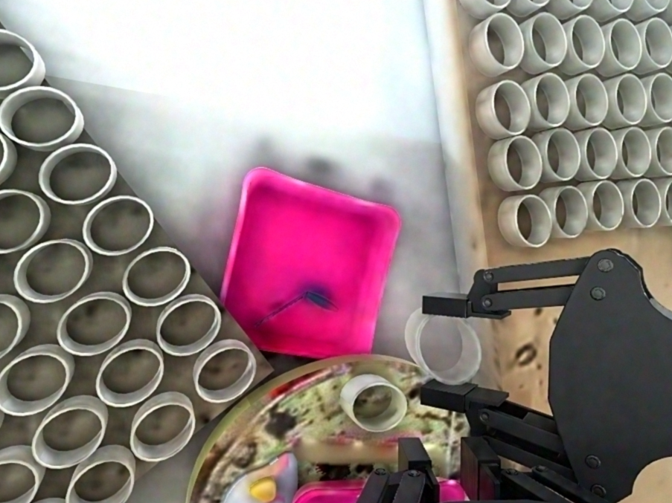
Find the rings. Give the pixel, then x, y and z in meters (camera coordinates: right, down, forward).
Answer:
[34,456], at (-0.145, 0.098, 0.247)

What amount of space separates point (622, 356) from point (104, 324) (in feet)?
0.79

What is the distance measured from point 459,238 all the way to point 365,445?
0.512 ft

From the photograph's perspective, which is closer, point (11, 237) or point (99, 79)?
point (11, 237)

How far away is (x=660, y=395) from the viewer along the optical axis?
6.76 inches

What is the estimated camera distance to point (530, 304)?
0.20 m

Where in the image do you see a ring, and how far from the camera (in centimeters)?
(471, 351), 23.4 centimeters

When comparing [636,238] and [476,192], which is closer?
[476,192]

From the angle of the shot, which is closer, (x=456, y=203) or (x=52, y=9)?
(x=52, y=9)

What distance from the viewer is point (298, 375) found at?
0.29 metres

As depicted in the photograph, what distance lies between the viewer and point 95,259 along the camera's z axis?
0.27 meters

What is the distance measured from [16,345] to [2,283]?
0.03 m

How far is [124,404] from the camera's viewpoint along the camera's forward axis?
10.22 inches

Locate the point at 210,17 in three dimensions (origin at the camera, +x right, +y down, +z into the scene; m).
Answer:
(-0.077, -0.143, 0.315)

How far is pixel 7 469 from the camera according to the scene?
260mm

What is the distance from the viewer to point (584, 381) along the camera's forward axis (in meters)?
0.18

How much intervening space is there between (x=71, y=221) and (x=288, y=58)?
0.544 ft

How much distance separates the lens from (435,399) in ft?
0.72

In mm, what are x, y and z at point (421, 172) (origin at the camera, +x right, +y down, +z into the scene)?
(61, -56, 365)
